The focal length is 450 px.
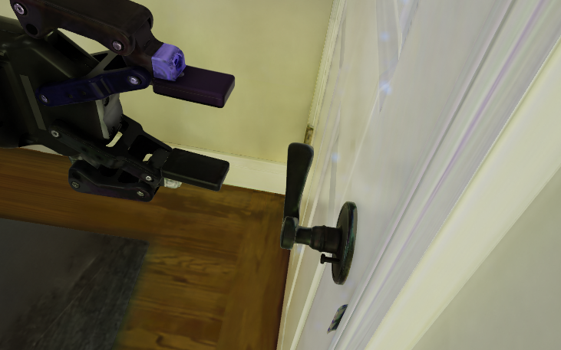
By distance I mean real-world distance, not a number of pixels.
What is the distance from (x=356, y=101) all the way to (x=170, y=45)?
0.829 feet

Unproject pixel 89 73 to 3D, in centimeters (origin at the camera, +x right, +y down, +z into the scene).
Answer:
(-9.9, -5.3, 23.2)

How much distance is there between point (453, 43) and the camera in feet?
0.607

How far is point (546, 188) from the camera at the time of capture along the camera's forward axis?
103 mm

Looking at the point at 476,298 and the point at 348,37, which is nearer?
the point at 476,298

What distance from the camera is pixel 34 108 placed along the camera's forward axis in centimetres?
25.9

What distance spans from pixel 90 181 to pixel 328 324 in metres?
0.222

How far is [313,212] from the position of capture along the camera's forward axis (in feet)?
2.558

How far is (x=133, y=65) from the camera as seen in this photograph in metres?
0.225

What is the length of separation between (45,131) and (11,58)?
50mm

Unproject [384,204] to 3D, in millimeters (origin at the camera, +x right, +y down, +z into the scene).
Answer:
(60, 17, 258)

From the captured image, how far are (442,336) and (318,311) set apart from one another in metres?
0.322

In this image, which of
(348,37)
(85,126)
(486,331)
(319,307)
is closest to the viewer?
(486,331)

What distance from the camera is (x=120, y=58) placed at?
0.799ft

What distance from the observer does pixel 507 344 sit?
0.107 meters

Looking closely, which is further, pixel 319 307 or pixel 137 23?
pixel 319 307

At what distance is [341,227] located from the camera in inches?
13.87

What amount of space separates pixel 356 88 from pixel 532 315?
1.253 feet

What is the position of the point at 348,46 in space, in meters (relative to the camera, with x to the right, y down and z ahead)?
(0.097, -0.185, 0.644)

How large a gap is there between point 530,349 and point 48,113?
0.851 ft

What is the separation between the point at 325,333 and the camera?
15.24 inches

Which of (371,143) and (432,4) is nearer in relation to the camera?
(432,4)

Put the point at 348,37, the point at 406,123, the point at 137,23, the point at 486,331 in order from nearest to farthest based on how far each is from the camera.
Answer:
the point at 486,331 → the point at 137,23 → the point at 406,123 → the point at 348,37
